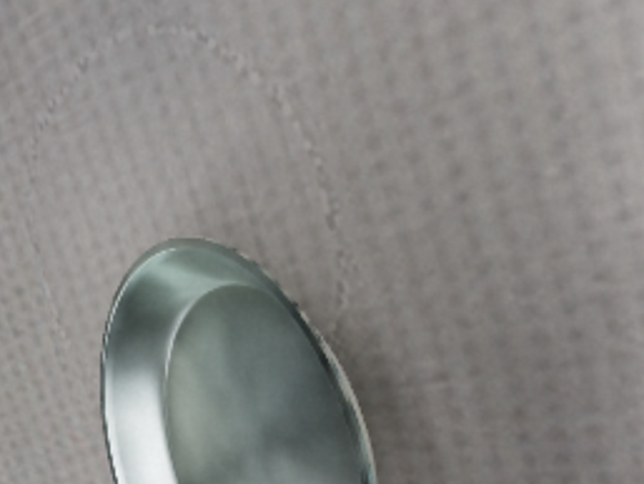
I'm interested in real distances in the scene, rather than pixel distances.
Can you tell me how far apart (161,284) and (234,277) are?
0.033m

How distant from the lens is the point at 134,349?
10.18 inches

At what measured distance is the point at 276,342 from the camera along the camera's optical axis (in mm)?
211

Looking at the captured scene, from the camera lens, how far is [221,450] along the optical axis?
0.238 metres

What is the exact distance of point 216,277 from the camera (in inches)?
8.90

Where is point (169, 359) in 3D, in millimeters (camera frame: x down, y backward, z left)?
(45, -259, 54)

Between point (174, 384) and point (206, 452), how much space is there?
28 millimetres

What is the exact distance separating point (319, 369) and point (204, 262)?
0.050m

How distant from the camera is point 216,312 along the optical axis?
0.234m

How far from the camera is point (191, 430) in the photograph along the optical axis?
252 mm

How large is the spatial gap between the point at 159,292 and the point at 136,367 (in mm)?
37

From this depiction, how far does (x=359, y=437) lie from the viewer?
16.3 cm

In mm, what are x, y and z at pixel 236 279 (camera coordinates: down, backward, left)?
(13, -220, 25)

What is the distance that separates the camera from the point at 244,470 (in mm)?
229

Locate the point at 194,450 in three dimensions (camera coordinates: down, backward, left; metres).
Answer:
(0.077, -0.252, 0.045)

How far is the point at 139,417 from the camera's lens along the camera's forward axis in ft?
0.871
